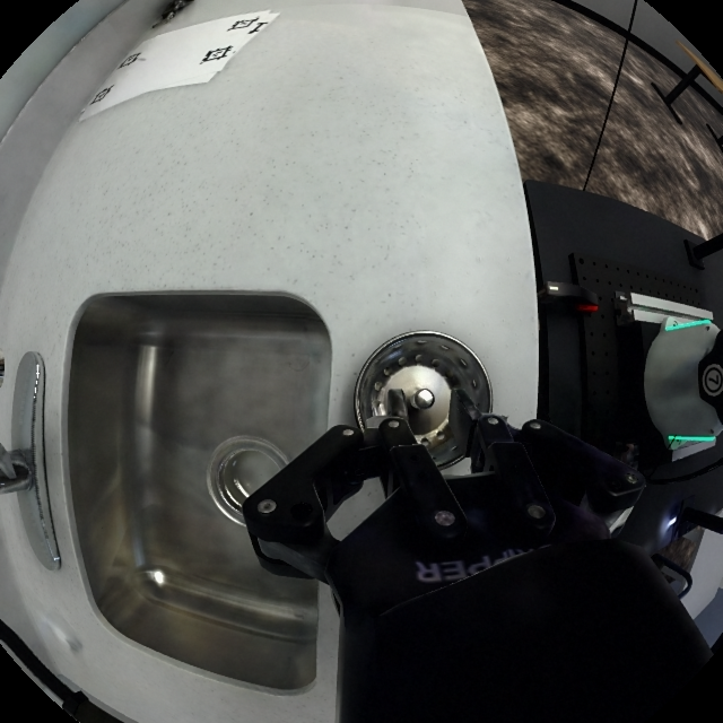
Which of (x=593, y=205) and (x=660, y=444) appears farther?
(x=593, y=205)

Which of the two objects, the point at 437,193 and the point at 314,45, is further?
the point at 314,45

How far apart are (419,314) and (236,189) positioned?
0.597 feet

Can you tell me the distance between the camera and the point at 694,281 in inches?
14.42

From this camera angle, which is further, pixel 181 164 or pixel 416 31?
pixel 416 31

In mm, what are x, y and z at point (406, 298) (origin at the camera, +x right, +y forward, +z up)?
(31, 212, 43)

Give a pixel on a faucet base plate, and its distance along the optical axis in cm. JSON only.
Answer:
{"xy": [25, 385], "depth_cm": 19.2}

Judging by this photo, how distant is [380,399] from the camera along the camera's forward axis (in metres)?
0.201

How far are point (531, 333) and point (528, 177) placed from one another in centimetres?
142.5

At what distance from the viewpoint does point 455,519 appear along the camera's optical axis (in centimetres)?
6.8

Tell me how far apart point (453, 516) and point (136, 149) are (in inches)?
16.48

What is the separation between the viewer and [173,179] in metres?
0.225

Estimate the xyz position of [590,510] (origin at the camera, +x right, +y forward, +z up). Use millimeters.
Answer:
(75, 77, -49)

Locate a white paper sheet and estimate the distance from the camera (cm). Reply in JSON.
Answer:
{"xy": [197, 48], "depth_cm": 25.1}

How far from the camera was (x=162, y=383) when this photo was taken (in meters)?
0.353

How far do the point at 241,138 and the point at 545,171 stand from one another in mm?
1558

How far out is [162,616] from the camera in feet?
0.836

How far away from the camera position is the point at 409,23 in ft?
0.835

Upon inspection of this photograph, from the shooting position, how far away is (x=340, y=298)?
21.2cm
